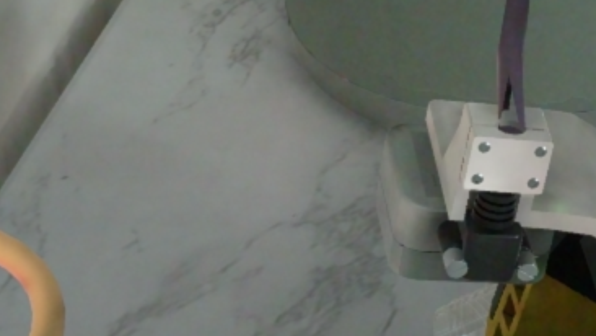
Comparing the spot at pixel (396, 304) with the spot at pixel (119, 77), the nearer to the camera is the spot at pixel (396, 304).
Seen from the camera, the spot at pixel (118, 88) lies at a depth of 85.2 cm.
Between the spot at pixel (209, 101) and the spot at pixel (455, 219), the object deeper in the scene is the spot at pixel (209, 101).
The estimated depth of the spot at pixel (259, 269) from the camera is 73.8 cm.
